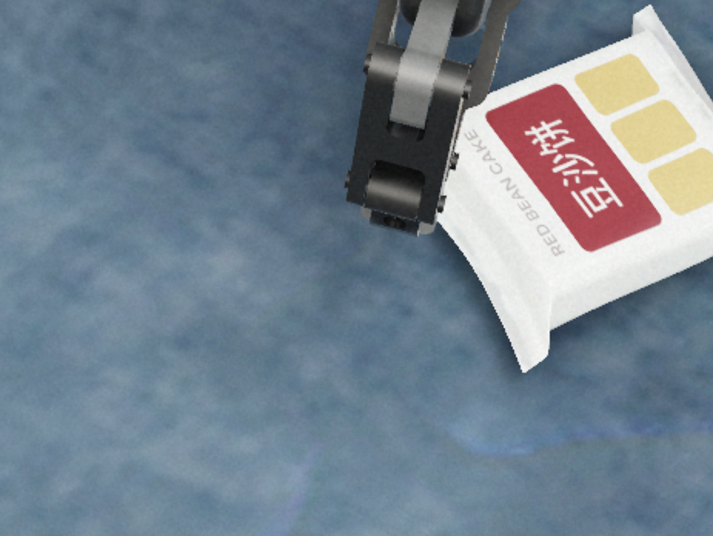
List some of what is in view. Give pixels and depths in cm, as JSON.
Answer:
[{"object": "white snack packet", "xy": [655, 151], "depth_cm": 71.6}]

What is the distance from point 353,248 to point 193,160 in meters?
0.059

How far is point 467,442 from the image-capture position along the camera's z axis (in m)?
0.695

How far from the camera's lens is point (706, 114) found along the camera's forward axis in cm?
72.4

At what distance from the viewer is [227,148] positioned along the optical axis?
0.739m

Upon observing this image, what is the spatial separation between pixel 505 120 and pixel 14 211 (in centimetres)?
15.6

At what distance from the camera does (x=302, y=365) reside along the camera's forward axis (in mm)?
703

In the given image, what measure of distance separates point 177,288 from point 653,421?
0.152 metres

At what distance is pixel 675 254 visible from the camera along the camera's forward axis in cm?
70.9

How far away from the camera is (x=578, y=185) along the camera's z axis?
0.708 meters

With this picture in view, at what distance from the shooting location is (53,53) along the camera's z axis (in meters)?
0.751

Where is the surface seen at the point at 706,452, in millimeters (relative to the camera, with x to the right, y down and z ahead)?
(106, 56, 699)

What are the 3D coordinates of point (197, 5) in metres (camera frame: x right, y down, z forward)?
(-0.053, -0.087, 0.765)

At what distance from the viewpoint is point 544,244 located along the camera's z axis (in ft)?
2.288
